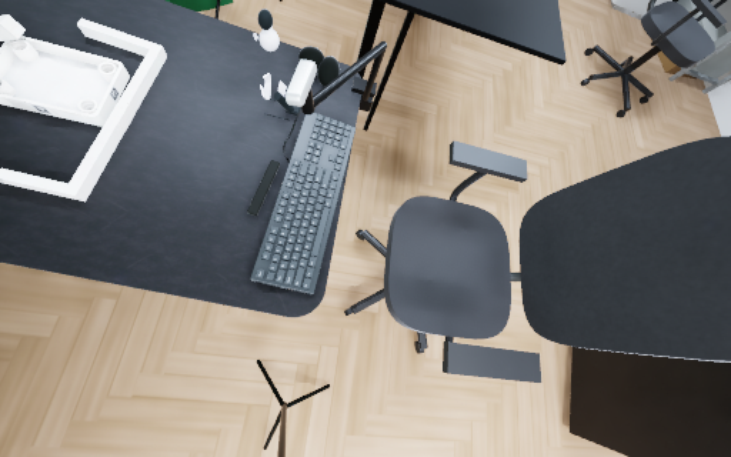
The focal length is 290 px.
The long black bar at x=269, y=180 vs point x=142, y=423: is the first one farther from the camera? True or false?
Answer:
False.
Hey, which is nearer the camera, point x=498, y=353 or point x=500, y=302? Tell me briefly.
Answer:
The closer one is point x=498, y=353.
Need the farther of point x=430, y=439 and the keyboard at x=309, y=226 from the camera. Tell me briefly.
Answer:
Point x=430, y=439.
Does point x=186, y=59 lie farther from the camera than point x=80, y=450? True or false?
Answer:
False.
What is the distance between the camera and point x=646, y=174? (Unit: inches) Tell me briefly.
Answer:
Maybe 27.9 inches.
